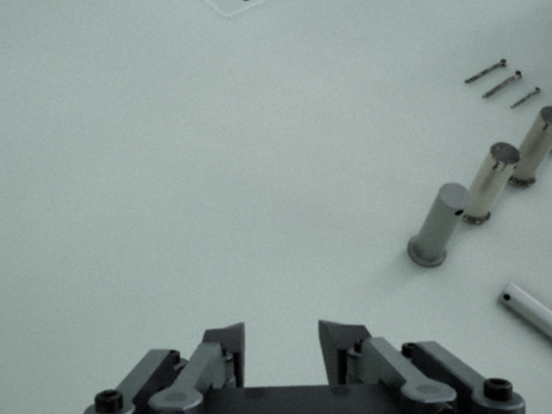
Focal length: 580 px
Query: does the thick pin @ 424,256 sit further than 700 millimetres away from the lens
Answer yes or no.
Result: No
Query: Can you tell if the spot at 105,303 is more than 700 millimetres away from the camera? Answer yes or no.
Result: No
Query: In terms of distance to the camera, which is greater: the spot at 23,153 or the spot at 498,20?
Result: spot at 498,20
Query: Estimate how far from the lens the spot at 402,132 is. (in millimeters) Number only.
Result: 469
